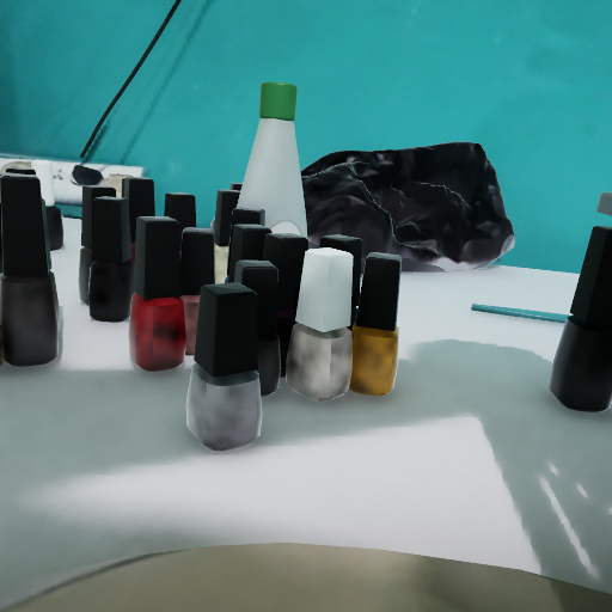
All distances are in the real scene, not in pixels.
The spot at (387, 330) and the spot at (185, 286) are 11 cm apart.
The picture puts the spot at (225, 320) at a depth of 20 cm.
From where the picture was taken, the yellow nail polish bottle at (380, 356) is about 26 cm away.
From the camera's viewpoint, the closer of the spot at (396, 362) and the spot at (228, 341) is the spot at (228, 341).
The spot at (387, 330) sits 27 cm from the camera.
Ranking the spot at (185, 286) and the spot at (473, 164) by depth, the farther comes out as the spot at (473, 164).
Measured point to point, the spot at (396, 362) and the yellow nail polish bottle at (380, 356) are 1 cm apart.
